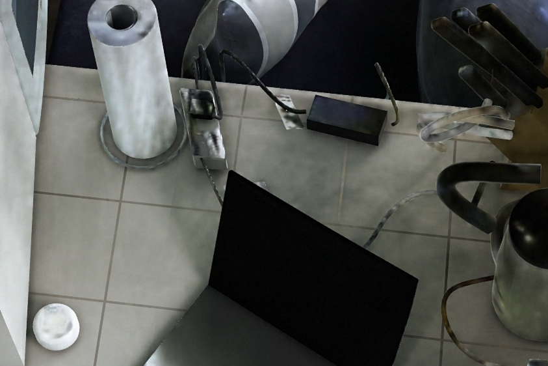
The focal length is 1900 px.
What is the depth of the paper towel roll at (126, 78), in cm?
252.4
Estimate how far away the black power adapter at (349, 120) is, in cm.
266.5
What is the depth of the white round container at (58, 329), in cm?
250.6
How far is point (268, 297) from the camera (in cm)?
250.4
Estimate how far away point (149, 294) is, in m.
2.57
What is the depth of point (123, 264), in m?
2.59
